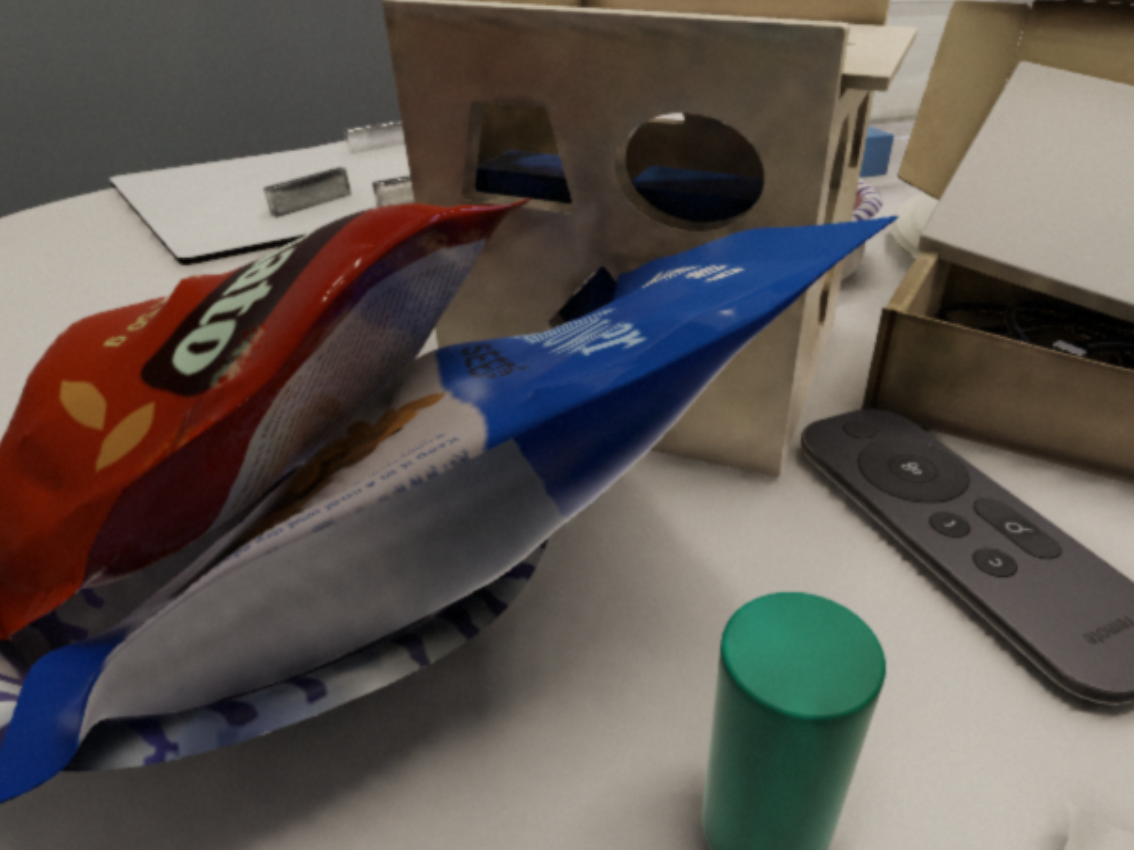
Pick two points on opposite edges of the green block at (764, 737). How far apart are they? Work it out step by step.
Real span ≈ 2.8 cm
Endpoints: (711, 731), (861, 748)
Apparent span = √((861 − 711)² + (748 − 731)²) = 151 px
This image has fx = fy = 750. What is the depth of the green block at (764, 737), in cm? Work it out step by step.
Depth = focal length × real span ÷ apparent span = 750 × 2.8 ÷ 151 = 13.9 cm
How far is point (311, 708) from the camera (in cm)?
14.5
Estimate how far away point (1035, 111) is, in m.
0.349
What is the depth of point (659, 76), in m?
0.213
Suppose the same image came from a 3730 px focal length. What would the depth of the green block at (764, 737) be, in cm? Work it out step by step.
Depth = focal length × real span ÷ apparent span = 3730 × 2.8 ÷ 151 = 69.2 cm
